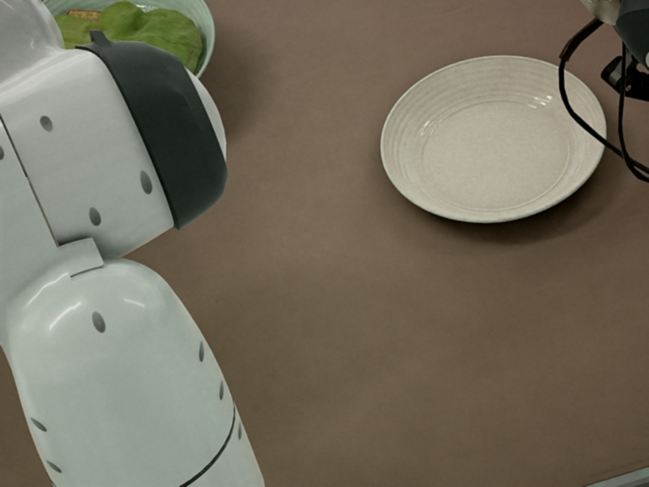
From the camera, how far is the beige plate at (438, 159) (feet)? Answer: 5.4
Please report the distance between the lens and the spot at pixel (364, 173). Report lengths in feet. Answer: 5.4
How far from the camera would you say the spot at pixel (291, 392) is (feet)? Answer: 5.0
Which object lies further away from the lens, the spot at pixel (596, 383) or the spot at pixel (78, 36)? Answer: spot at pixel (78, 36)
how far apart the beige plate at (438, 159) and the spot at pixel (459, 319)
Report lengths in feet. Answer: 0.6
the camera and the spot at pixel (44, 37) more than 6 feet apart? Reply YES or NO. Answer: NO
